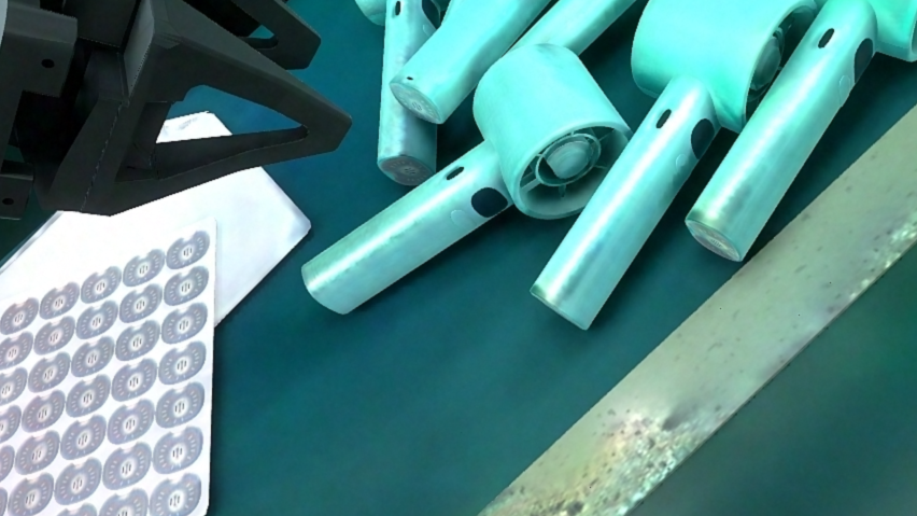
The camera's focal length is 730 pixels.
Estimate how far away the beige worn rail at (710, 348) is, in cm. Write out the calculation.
Physical span ≈ 3.6 cm
Edge pixels: (685, 321), (754, 395)
Span in the image = √((754 − 685)² + (395 − 321)²) = 101 px
Depth = focal length × physical span / span in the image = 730 × 3.6 / 101 = 26.0 cm
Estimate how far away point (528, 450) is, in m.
0.28
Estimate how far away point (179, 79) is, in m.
0.19
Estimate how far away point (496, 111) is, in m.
0.29
